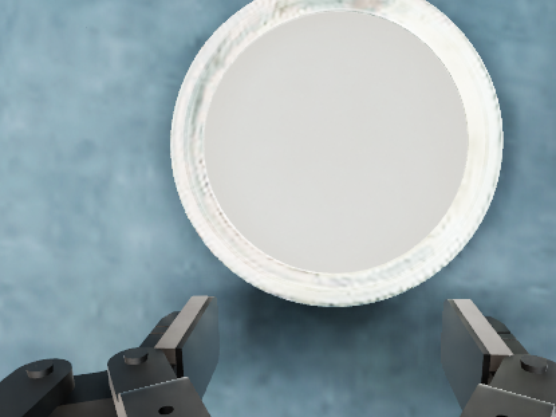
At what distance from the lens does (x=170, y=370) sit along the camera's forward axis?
104 mm

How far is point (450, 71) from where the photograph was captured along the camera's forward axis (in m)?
0.16

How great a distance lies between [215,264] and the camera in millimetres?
173

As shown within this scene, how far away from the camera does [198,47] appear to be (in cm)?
17.9

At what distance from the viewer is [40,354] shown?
0.579 ft

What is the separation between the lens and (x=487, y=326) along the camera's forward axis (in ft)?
0.40

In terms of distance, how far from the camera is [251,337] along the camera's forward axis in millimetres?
170

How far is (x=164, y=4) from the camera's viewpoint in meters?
0.18
